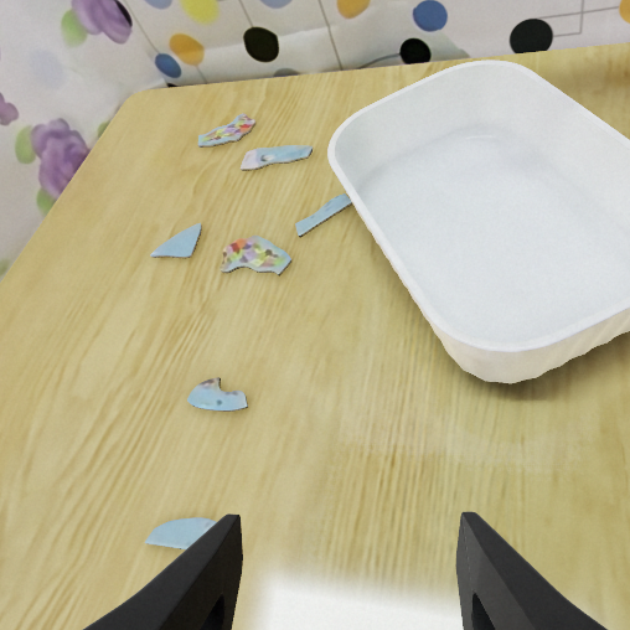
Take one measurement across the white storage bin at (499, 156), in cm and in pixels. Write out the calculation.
Physical size ≈ 17.1 cm
Edges: (402, 280), (625, 137)
Size in the image = sqrt((625 - 402)^2 + (280 - 137)^2) = 265 px
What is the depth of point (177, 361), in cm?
39.4
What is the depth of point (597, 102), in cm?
44.7
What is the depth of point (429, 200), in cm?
42.1
